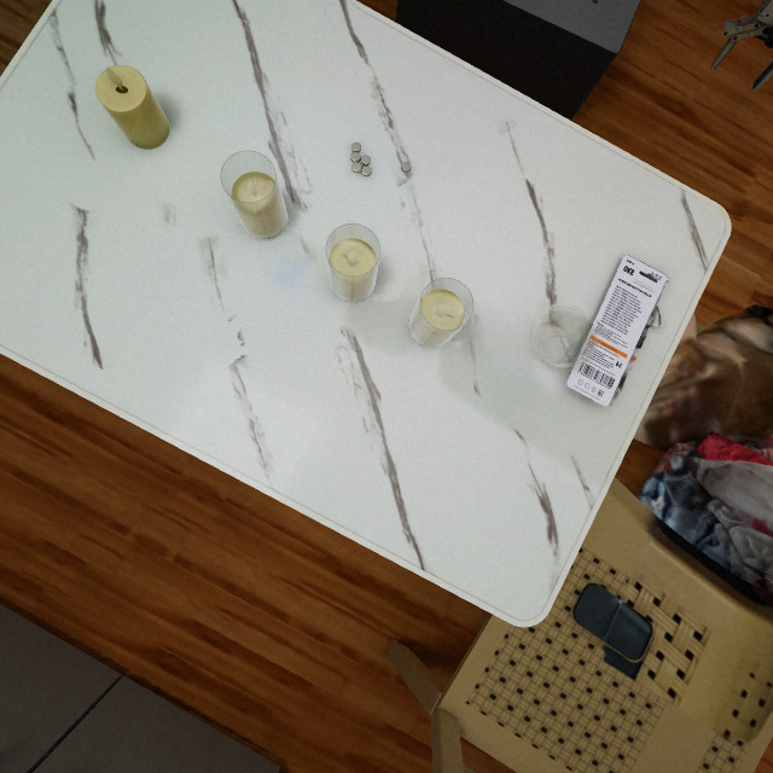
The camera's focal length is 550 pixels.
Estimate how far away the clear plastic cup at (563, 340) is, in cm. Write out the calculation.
Actual size ≈ 7.2 cm
Opposite edges: (563, 303), (563, 370)
Size in pixels = 370 - 303 = 67 px
Depth = focal length × actual size / size in pixels = 550 × 7.2 / 67 = 59.1 cm
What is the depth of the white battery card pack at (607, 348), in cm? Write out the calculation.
Actual size ≈ 17.1 cm
Opposite edges: (586, 396), (646, 264)
Size in pixels = √((646 - 586)² + (396 - 264)²) = 145 px
Depth = focal length × actual size / size in pixels = 550 × 17.1 / 145 = 64.9 cm
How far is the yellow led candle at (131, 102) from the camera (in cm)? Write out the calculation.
Actual size ≈ 9.7 cm
Opposite edges: (106, 68), (162, 144)
Size in pixels = √((162 - 106)² + (144 - 68)²) = 94 px
Depth = focal length × actual size / size in pixels = 550 × 9.7 / 94 = 56.8 cm
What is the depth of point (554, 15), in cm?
114.4
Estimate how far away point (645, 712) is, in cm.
92.7
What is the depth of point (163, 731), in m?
1.099
